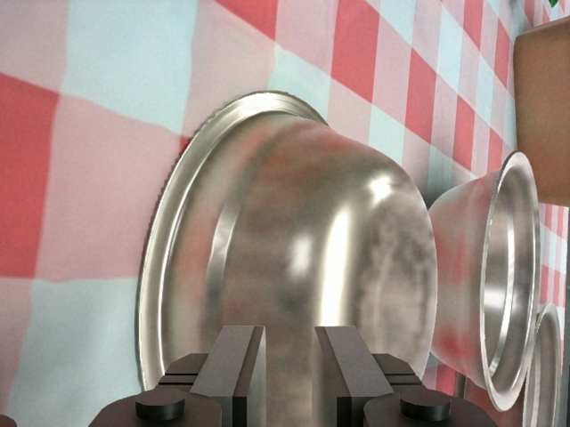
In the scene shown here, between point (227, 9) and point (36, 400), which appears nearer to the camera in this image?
point (36, 400)

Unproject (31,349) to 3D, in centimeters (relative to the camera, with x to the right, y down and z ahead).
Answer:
(-5.4, 2.9, 13.4)

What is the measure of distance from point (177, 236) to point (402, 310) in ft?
0.239

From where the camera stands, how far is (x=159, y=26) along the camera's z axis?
0.164 metres

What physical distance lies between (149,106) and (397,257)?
8.4 centimetres

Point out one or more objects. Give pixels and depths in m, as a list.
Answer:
- steel bowl [501,260]: 0.385 m

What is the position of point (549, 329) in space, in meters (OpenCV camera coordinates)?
(0.190, 0.083, 0.457)

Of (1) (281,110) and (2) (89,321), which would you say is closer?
(2) (89,321)

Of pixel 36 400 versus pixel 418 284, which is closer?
pixel 36 400

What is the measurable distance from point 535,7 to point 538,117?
0.433ft

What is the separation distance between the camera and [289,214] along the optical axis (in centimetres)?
16.5

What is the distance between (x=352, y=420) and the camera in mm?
70

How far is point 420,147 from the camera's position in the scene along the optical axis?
0.332m

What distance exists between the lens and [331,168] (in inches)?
6.93

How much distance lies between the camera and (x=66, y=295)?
5.57 inches

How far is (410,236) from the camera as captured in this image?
196 mm

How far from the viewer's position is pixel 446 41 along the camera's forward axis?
14.28 inches

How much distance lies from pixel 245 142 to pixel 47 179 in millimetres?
61
